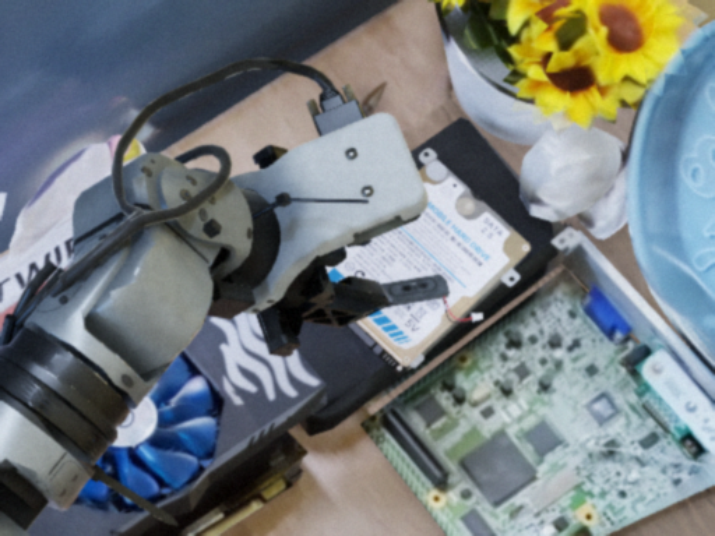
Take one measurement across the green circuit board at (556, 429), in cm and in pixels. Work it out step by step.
Actual span ≈ 12.7 cm
Edges: (473, 339), (639, 519)
Apparent span = √((639 - 473)² + (519 - 339)²) = 245 px
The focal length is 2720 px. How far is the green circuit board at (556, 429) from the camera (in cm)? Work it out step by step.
Depth = focal length × actual span / apparent span = 2720 × 12.7 / 245 = 141.0 cm
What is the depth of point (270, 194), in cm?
123.5
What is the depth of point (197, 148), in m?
1.23
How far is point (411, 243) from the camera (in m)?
1.39
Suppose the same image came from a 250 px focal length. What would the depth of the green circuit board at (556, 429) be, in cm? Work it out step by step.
Depth = focal length × actual span / apparent span = 250 × 12.7 / 245 = 13.0 cm
